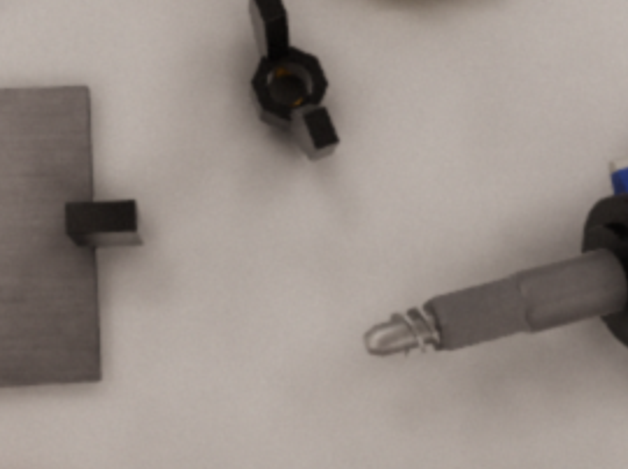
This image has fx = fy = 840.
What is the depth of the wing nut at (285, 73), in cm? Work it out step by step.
Real size ≈ 2.5 cm
Opposite edges: (249, 89), (318, 59)
Size in pixels = √((318 - 249)² + (89 - 59)²) = 75 px
Distance from the camera = focal length · real size / size in pixels = 840 · 2.5 / 75 = 28.0 cm
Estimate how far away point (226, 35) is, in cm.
29.4
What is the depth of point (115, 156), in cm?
28.9
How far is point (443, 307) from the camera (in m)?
0.249
